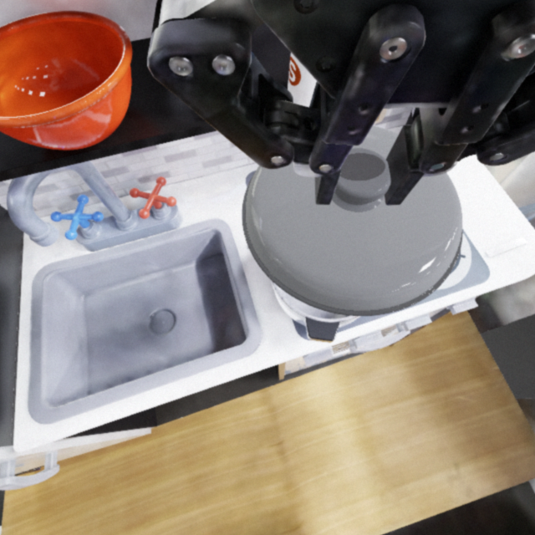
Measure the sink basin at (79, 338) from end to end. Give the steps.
Actual size ≈ 25.7 cm
Edge pixels: (29, 349), (248, 286)
Size in the image = sqrt((248 - 29)^2 + (349 - 286)^2) = 228 px
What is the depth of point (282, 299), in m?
0.343
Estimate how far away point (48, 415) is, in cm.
34.2
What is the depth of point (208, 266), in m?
0.498
